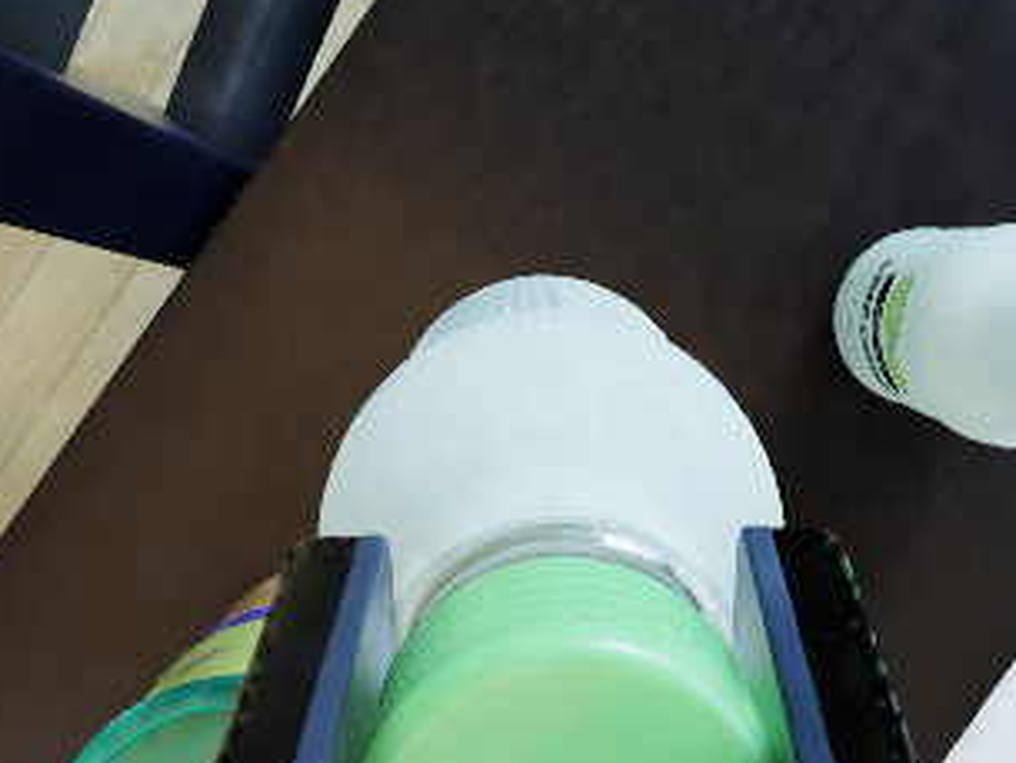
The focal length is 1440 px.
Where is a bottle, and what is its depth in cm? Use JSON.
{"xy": [921, 324], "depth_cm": 31.1}
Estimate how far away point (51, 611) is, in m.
0.42
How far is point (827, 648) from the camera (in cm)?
8.6
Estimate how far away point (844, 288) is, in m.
0.39
